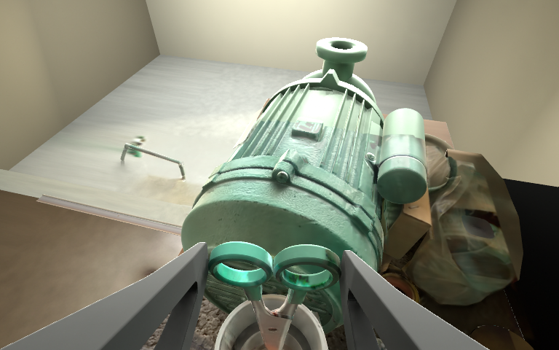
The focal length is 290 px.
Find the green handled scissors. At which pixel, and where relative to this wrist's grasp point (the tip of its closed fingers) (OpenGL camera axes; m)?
[270,322], offset (-0.003, -0.049, -0.048)

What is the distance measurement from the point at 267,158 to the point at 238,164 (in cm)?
2.8

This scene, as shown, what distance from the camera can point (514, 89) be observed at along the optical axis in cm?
147.0

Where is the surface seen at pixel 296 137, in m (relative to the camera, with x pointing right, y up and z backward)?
(0.017, 0.038, -0.290)

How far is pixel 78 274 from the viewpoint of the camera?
133.5cm

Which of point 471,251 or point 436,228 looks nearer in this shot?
point 436,228

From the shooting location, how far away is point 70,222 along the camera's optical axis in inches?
60.58

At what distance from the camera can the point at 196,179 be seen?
79.15 inches

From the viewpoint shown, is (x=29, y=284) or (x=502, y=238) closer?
(x=502, y=238)

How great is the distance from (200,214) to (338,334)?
0.773 feet

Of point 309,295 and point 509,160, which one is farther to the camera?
point 509,160

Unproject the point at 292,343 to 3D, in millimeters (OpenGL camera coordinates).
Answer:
(11, -132, -225)

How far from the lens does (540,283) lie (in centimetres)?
60.9

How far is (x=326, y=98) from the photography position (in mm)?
366

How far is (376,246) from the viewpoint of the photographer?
0.812 ft

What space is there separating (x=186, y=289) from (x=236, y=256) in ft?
0.069

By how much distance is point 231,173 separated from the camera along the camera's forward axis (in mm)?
252

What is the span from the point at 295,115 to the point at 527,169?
143.1 centimetres
